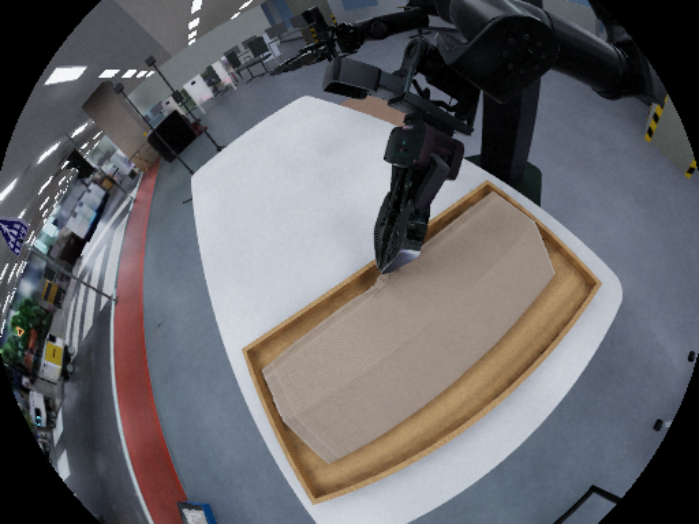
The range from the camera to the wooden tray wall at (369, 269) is 360 mm.
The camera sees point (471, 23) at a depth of 127 mm.
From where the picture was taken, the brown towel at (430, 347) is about 255 mm away.
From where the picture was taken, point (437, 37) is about 173 mm away.
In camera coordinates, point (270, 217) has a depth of 522 mm.
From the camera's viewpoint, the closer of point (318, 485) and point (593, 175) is point (318, 485).
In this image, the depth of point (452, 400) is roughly 252 mm.
